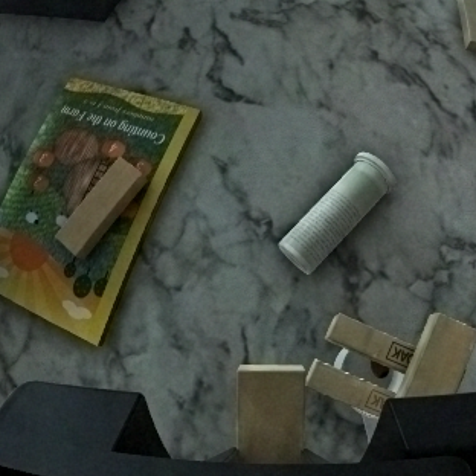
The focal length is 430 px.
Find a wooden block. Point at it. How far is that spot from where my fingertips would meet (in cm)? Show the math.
Where the fingertips would meet: at (268, 456), depth ≈ 14.9 cm
Wooden block: at (266, 391), depth ≈ 14.6 cm
Forward = object depth − fingertip depth = 14.6 − 14.9 = -0.3 cm
Right of the fingertips ≈ -0.1 cm
Down from the fingertips ≈ -2.9 cm
Distance = √(forward² + right² + down²) = √((-0.3)² + (-0.1)² + (-2.9)²) = 2.9 cm
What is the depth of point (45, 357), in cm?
28.6
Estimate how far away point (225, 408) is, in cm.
27.1
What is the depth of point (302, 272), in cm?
28.9
